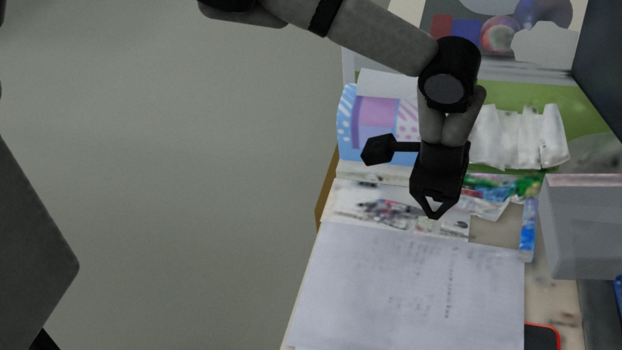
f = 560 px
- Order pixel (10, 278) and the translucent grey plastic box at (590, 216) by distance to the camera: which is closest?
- pixel (10, 278)
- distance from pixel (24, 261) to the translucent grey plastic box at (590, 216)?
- Just about 74.2 centimeters.
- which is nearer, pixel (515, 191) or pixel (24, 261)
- I'd say pixel (24, 261).
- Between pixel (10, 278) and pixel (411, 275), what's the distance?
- It comes to 51.5 centimeters.
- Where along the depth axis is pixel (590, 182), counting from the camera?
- About 81.2 centimeters from the camera.
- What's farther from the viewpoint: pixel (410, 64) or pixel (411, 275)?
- Pixel (411, 275) is farther.
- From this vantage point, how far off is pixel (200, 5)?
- The camera is 62.8 centimeters from pixel (200, 5).
